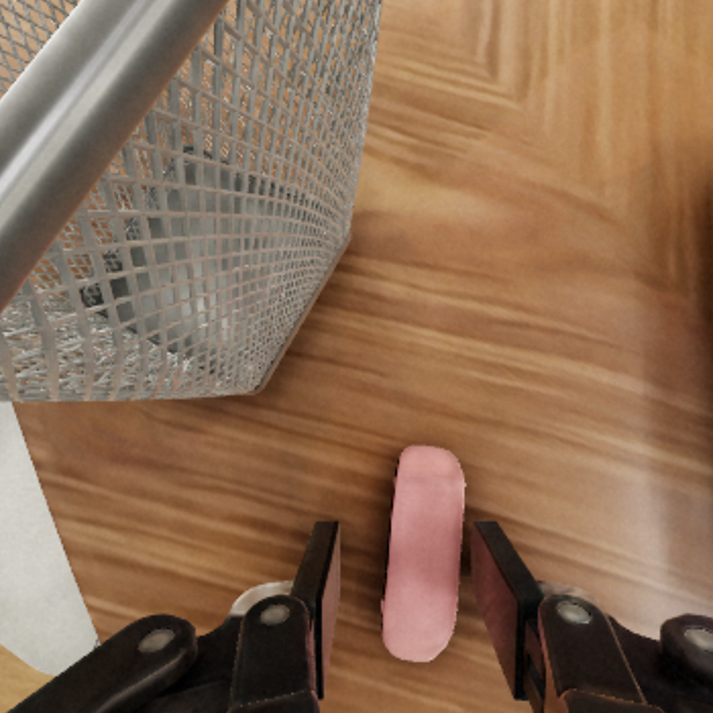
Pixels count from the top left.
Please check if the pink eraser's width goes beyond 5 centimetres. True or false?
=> false
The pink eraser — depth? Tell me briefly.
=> Close to 11.2 centimetres.
